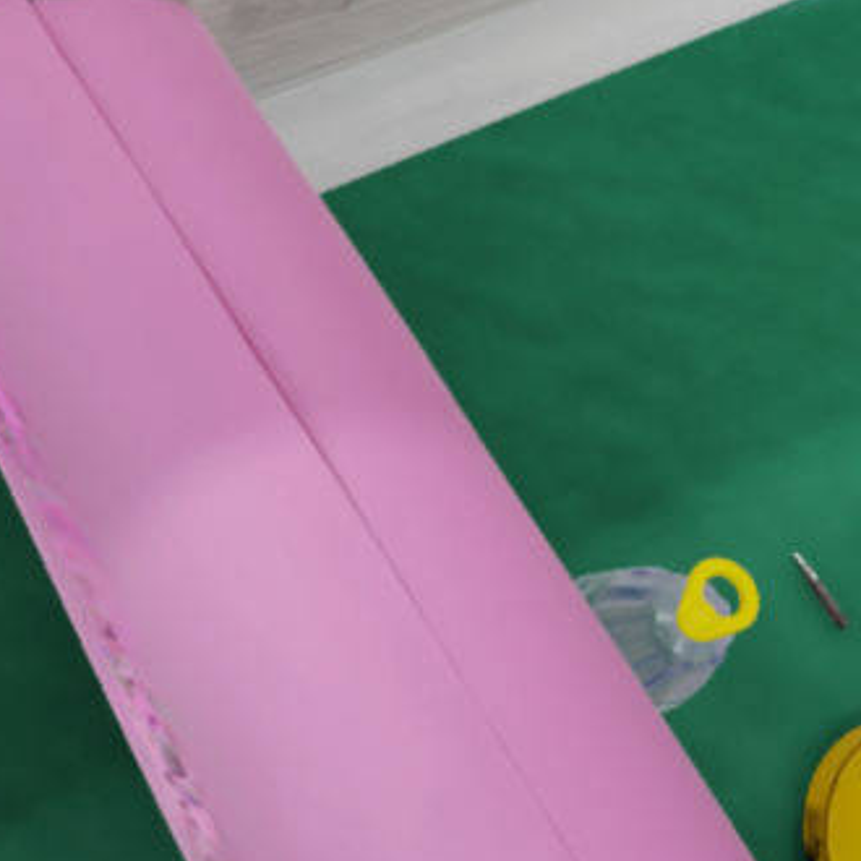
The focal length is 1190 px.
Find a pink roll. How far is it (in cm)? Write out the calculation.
Position in the image: (317, 549)
Endpoints: (125, 736), (511, 488)
Size in pixels = sqrt((511 - 125)**2 + (736 - 488)**2) = 459 px
Real size ~ 11.3 cm
Distance = focal length * real size / size in pixels = 1190 * 11.3 / 459 = 29.3 cm
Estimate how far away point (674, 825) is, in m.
0.273
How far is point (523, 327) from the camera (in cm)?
42.2
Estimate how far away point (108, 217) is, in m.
0.295
